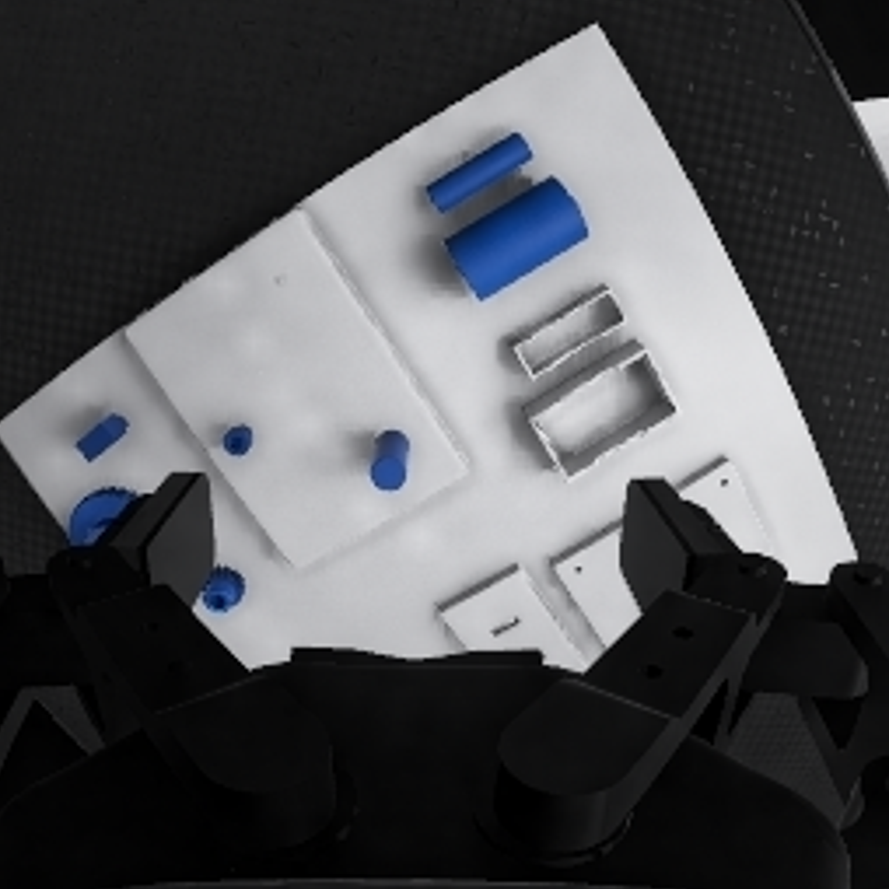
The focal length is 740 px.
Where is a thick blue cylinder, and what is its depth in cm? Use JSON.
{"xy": [505, 232], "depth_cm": 31.4}
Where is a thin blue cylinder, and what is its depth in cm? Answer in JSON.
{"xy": [505, 148], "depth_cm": 32.2}
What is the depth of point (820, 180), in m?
0.348
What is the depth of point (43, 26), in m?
0.322
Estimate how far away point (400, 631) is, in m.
0.393
